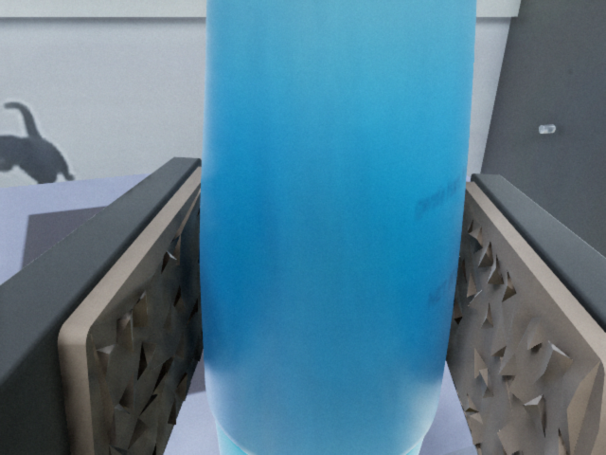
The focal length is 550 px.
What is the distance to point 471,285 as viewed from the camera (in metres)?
0.067

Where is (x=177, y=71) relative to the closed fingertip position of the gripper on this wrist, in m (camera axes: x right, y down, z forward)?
(-0.070, -0.085, 0.207)

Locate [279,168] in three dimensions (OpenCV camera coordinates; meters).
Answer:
(-0.002, -0.005, 0.046)

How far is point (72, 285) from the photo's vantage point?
0.138 feet

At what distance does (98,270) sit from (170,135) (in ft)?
0.889

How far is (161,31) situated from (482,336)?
0.854ft

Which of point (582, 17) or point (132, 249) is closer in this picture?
point (132, 249)

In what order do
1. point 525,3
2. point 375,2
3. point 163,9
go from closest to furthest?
point 375,2 → point 163,9 → point 525,3

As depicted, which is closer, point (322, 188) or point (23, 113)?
point (322, 188)

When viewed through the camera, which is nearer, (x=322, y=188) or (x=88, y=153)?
(x=322, y=188)

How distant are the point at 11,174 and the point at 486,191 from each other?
0.282 meters

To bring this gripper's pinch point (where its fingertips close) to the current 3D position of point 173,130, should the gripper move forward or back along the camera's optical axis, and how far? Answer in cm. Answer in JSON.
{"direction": "forward", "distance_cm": 22.1}

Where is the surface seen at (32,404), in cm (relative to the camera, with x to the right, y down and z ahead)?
(-1.7, 1.1, 3.5)

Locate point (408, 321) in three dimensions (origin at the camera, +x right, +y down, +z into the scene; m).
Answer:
(0.011, 0.010, 0.058)

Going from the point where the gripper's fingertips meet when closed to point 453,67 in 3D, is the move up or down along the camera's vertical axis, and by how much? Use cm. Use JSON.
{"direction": "up", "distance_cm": 1.8}

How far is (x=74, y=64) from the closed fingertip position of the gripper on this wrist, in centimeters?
24.0

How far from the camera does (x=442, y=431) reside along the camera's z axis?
122 millimetres

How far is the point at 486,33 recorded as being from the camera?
0.331 metres

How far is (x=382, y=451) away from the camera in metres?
0.066

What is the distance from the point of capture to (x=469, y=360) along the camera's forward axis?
2.63 inches

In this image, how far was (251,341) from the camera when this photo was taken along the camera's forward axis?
0.191 feet

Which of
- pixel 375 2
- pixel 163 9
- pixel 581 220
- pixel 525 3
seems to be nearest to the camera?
pixel 375 2

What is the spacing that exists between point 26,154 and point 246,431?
0.267 metres

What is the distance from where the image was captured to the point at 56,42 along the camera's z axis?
0.268m

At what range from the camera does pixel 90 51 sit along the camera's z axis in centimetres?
27.4

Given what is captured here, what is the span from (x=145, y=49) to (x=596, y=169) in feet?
0.776

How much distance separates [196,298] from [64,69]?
9.60 inches
